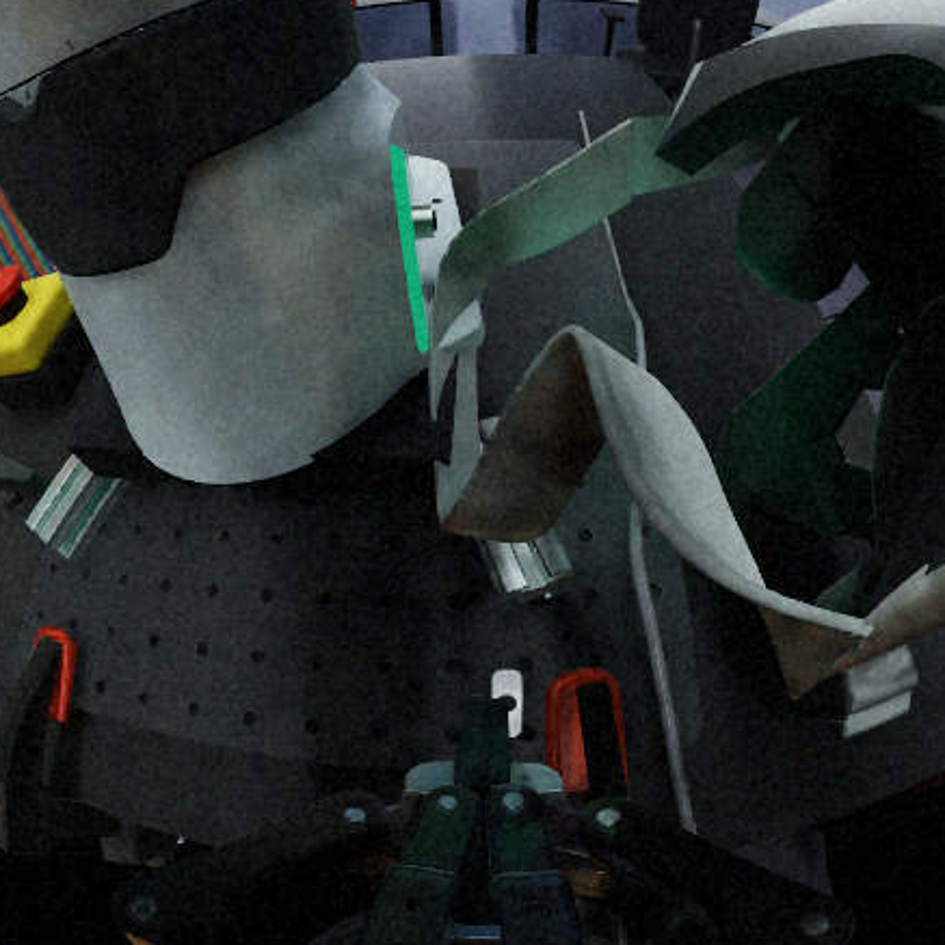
Compute the x-y correction (tool frame, no approach) needed to point the gripper at the surface at (812,556).
Right by 0.147 m, up by 0.014 m
From the jaws, how far left or right is the surface at (535,628)?
Right by 0.016 m
Is the gripper more to the left than the surface at (896,662) is? Reply YES or NO.
YES
How far in front of the tool tip does the surface at (535,628) sit along the gripper's axis, ignoring sideways offset?
0.053 m
The surface at (896,662): how far in front of the fingers, along the direction the hand points?
0.037 m
